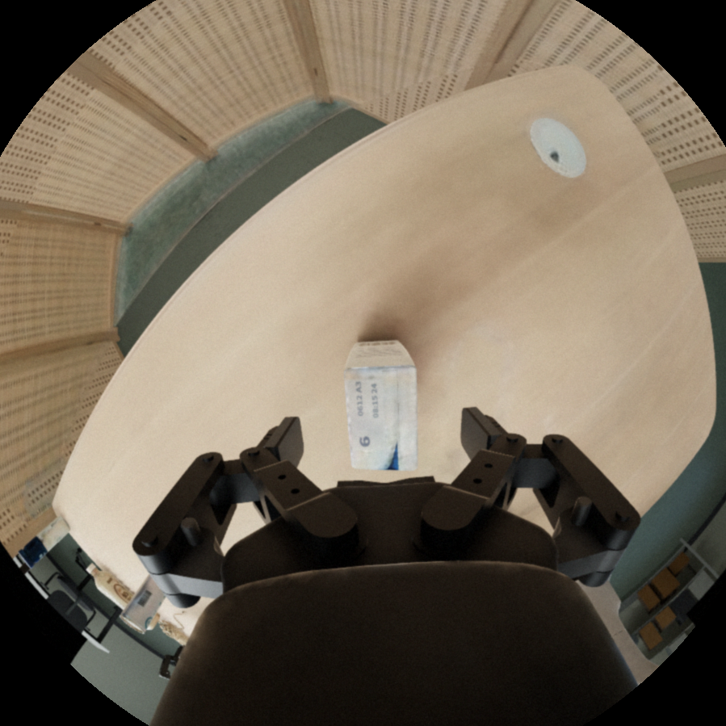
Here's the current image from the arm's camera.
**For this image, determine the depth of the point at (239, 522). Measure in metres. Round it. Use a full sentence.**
The camera's distance to the point at (239, 522) comes out to 0.30 m.

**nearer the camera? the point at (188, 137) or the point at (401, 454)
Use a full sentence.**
Of the point at (188, 137) and the point at (401, 454), the shallower in depth is the point at (401, 454).

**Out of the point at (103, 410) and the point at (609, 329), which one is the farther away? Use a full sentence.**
Of the point at (103, 410) and the point at (609, 329), the one with the larger depth is the point at (103, 410).

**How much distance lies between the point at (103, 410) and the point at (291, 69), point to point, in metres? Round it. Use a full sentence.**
distance from the point at (103, 410) to the point at (291, 69) is roughly 1.06 m

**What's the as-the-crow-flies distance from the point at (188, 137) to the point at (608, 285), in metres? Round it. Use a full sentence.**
Measured point to point, the point at (188, 137) and the point at (608, 285) are 1.21 m apart.

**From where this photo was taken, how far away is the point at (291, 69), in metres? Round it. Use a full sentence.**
By my estimate, the point at (291, 69) is 0.57 m from the camera.

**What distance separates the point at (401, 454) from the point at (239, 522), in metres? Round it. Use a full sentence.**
A string stretched from the point at (401, 454) to the point at (239, 522) would measure 0.27 m.

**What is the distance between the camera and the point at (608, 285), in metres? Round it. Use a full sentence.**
From the lens, the point at (608, 285) is about 0.23 m away.

